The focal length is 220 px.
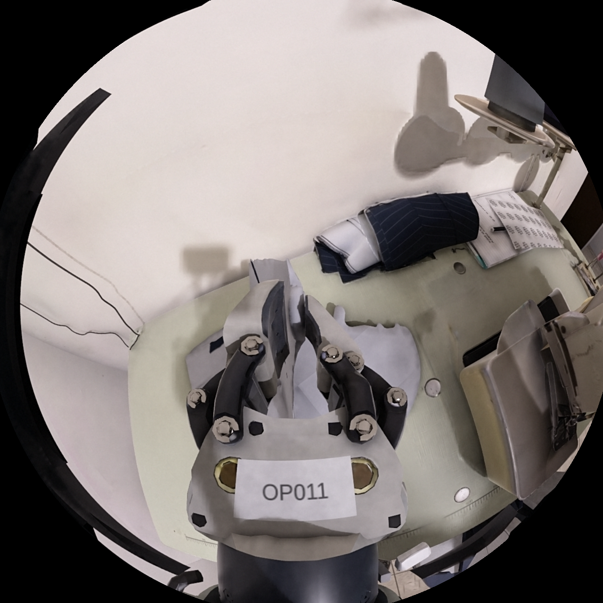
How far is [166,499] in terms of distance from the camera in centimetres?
24.3

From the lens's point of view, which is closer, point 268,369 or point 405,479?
point 268,369

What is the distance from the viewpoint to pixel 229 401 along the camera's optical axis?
6.2cm

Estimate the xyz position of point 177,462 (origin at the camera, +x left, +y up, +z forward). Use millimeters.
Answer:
(231, -301, 278)

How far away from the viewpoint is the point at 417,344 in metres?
0.276

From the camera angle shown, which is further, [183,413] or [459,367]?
[183,413]

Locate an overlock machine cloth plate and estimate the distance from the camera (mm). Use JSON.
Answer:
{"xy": [532, 316], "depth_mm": 159}

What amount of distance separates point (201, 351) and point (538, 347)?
50.2 cm

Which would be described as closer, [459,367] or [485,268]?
[459,367]

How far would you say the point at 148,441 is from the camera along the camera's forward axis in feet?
1.009

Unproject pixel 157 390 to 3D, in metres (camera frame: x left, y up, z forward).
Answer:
(0.299, -0.185, 0.354)

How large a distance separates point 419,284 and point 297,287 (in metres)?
0.265

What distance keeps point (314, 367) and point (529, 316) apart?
0.300 metres

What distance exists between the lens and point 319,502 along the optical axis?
0.044 m

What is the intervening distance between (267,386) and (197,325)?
1.153 feet

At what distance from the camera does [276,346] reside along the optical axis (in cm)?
11.7

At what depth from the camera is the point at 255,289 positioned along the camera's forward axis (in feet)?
0.308

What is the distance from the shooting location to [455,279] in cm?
29.7
